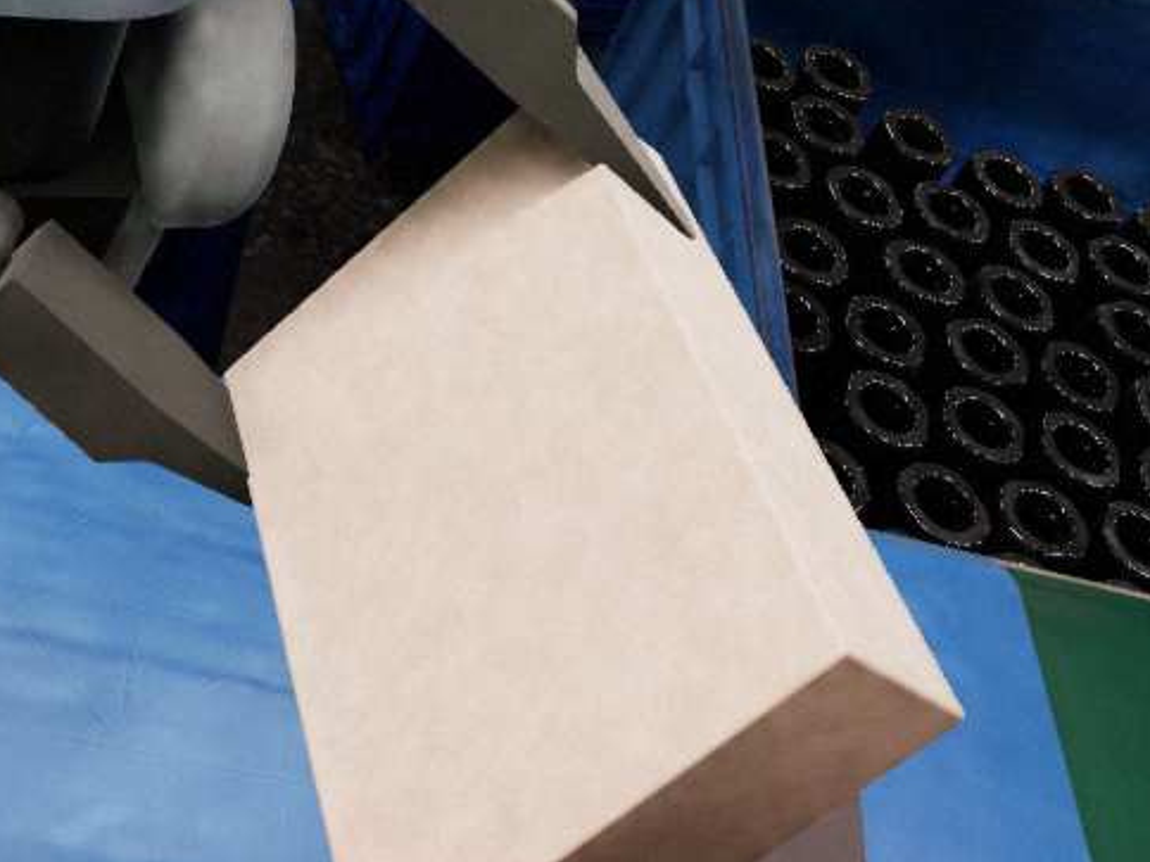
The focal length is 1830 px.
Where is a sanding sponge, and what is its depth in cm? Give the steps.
Position in the image: (443, 461)
Opposite edges: (292, 679), (795, 405)
Span in pixels = √((795 - 292)² + (679 - 405)²) = 573 px
Actual span ≈ 7.0 cm
Distance from the camera = focal length · actual span / span in pixels = 1830 · 7.0 / 573 = 22.4 cm
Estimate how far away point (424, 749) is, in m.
0.21
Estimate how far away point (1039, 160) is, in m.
1.26
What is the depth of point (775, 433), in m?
0.21
